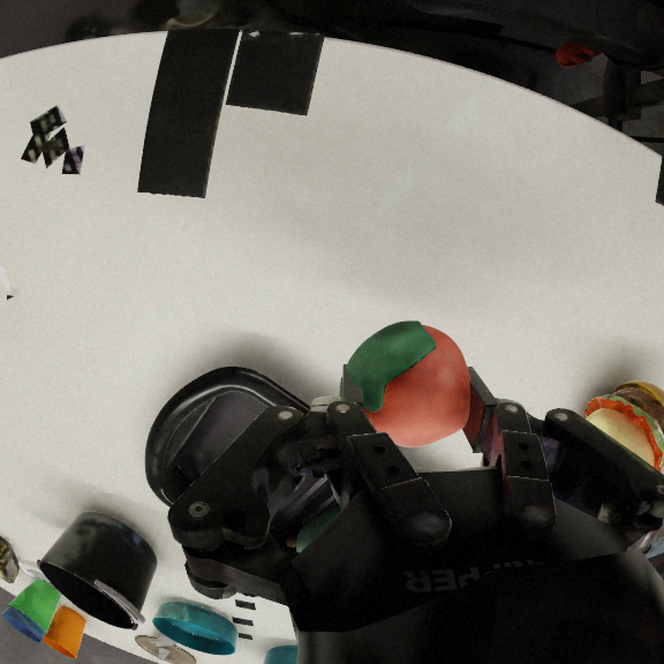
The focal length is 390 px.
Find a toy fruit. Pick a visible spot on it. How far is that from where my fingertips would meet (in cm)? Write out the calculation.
Where the fingertips would meet: pixel (406, 384), depth ≈ 17.2 cm
Toy fruit: pixel (423, 375), depth ≈ 13.5 cm
Ahead = object depth − fingertip depth = 13.5 − 17.2 = -3.7 cm
Right of the fingertips ≈ -0.1 cm
Down from the fingertips ≈ -0.8 cm
Distance = √(ahead² + right² + down²) = √((-3.7)² + (-0.1)² + (-0.8)²) = 3.8 cm
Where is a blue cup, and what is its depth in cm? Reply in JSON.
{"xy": [38, 635], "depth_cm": 34.2}
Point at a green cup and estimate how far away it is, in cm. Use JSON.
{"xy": [39, 606], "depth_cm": 37.7}
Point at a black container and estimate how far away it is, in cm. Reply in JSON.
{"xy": [107, 551], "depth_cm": 28.2}
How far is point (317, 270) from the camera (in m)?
0.23
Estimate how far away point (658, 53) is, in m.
0.14
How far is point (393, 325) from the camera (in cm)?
16.0
